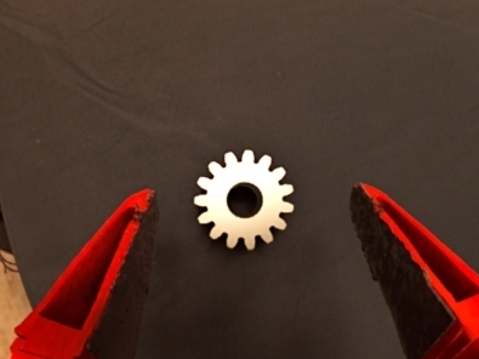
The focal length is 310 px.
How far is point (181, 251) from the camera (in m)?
0.145
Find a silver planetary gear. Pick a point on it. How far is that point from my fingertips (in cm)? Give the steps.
Where the fingertips would meet: pixel (253, 213), depth ≈ 9.9 cm
Silver planetary gear: pixel (231, 222), depth ≈ 12.4 cm
Ahead = object depth - fingertip depth = 12.4 - 9.9 = 2.5 cm
Right of the fingertips ≈ -0.7 cm
Down from the fingertips ≈ 1.0 cm
Total distance = √(ahead² + right² + down²) = √(2.5² + (-0.7)² + 1.0²) = 2.8 cm
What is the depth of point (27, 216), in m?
0.147
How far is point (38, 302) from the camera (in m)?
0.136
